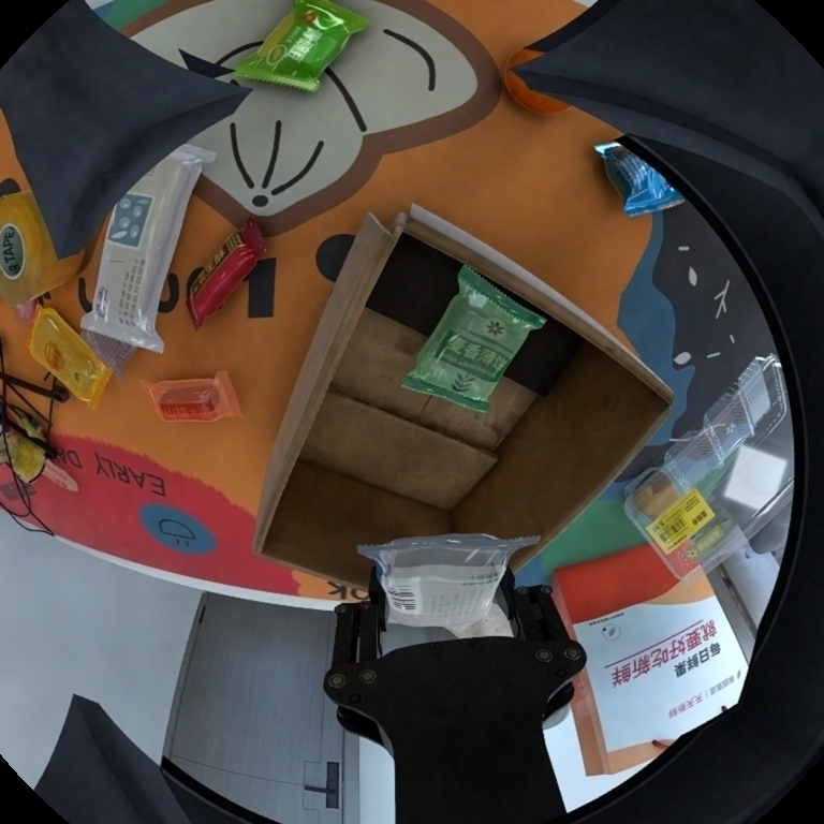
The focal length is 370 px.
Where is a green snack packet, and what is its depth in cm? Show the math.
Location: (482, 347)
Endpoints: (436, 327), (508, 364)
Size in the image = √((508 - 436)² + (364 - 327)²) = 81 px
Actual size ≈ 4.9 cm
Distance = focal length · actual size / size in the image = 370 · 4.9 / 81 = 22.4 cm
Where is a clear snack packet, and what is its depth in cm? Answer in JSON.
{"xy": [466, 589], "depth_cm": 14.0}
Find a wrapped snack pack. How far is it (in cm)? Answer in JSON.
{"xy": [138, 238], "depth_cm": 14.6}
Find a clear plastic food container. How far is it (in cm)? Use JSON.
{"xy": [677, 503], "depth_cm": 26.1}
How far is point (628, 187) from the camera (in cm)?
15.4
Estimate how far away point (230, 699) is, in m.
1.162
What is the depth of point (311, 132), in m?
0.155
